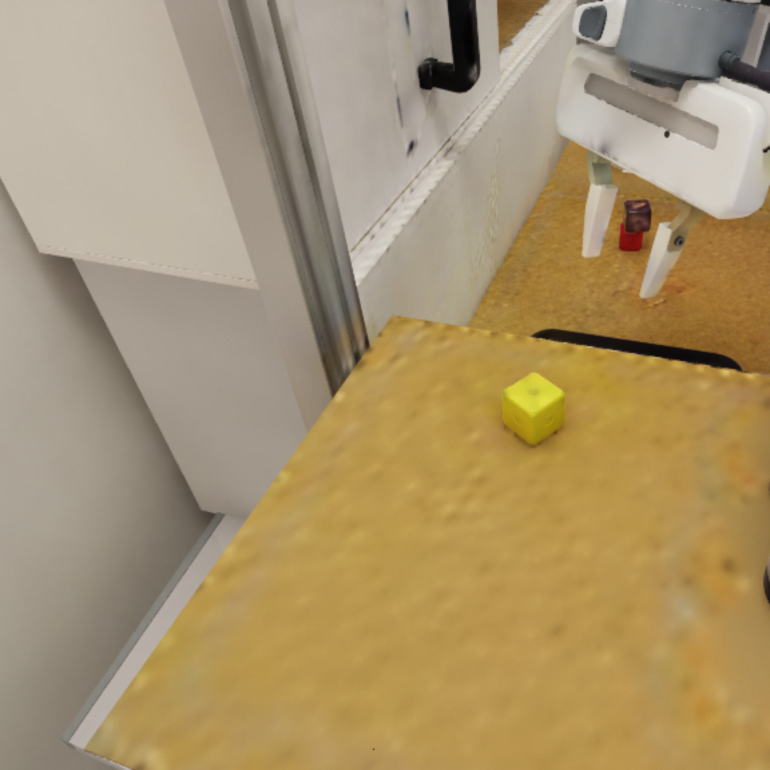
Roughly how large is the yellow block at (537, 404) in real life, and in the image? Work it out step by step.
True size ≈ 5.3 cm
Endpoints: (506, 425), (561, 389)
Size in the image = √((561 - 506)² + (425 - 389)²) = 66 px
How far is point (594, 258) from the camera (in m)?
1.117
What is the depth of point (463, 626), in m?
0.465
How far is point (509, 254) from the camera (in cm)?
114.5
